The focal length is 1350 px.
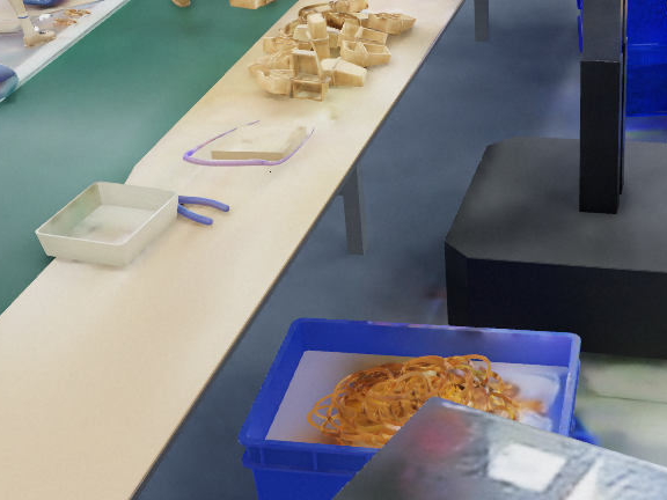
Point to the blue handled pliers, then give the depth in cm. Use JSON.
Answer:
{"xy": [209, 222], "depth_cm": 196.8}

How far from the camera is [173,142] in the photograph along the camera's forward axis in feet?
7.37

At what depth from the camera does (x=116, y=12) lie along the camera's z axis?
2.90 metres

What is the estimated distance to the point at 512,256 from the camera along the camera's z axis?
2790 millimetres

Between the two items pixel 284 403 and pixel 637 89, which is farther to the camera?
pixel 637 89

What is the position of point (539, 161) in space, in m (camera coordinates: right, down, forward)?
(0.482, -0.208, 3.168)

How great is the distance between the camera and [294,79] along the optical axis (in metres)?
2.35

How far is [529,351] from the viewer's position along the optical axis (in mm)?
2603

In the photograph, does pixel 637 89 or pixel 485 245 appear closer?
pixel 485 245

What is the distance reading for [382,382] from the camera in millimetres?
2552

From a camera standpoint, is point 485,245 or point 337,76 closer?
point 337,76

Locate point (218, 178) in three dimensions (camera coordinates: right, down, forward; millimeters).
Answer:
(-180, -111, 2112)

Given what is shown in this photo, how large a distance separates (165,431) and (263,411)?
3.048ft

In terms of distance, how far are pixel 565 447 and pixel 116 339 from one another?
710 millimetres

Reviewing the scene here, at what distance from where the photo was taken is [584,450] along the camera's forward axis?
2.00 meters

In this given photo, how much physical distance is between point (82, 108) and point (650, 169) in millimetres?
1344

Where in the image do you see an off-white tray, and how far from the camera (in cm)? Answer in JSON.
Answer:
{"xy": [89, 222], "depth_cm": 200.8}

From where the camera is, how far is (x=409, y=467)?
6.568 ft

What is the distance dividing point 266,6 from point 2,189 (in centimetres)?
89.0
